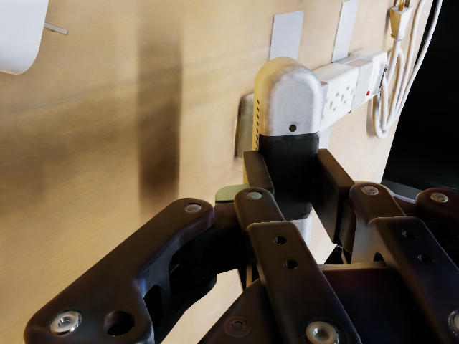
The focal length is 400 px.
EE-frame delta to the duct tape near <287, 29> ... Right by 2.5 centimeters, then up by 4.3 centimeters, then forward by 13.4 centimeters
